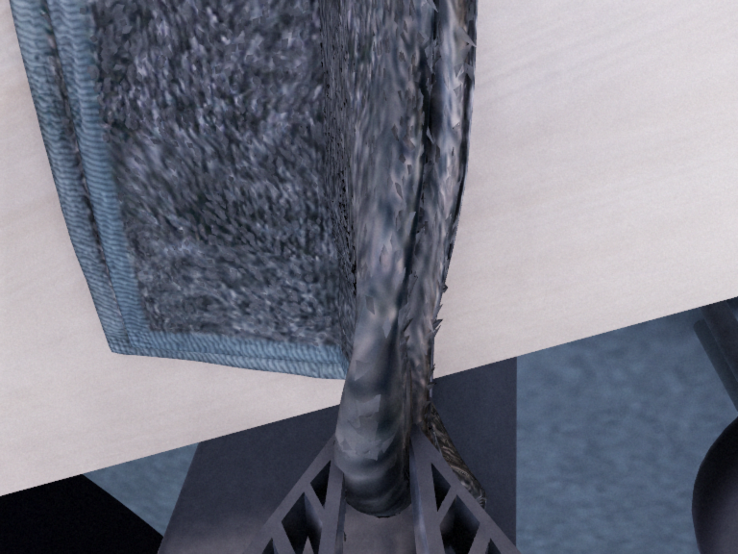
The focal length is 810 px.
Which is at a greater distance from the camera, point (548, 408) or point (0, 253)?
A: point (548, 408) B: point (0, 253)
A
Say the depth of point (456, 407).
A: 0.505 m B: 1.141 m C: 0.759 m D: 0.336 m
D
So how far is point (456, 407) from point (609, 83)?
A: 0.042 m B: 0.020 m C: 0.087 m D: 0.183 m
D
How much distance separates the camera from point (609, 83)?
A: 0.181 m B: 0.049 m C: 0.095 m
A
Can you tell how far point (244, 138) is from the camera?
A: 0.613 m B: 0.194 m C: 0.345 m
B
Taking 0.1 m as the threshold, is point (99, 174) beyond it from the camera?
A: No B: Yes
B
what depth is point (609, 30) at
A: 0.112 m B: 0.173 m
B
